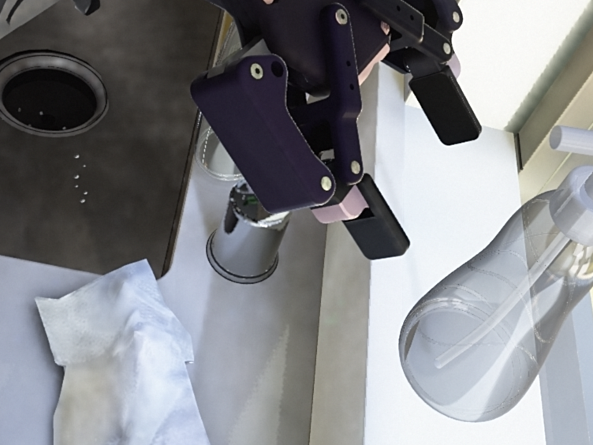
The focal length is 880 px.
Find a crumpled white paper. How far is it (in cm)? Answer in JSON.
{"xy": [151, 437], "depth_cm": 45.8}
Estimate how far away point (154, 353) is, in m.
0.474
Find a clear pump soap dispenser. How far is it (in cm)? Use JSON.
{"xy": [527, 273], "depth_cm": 38.1}
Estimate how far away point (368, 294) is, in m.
0.484
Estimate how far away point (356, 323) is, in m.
0.493
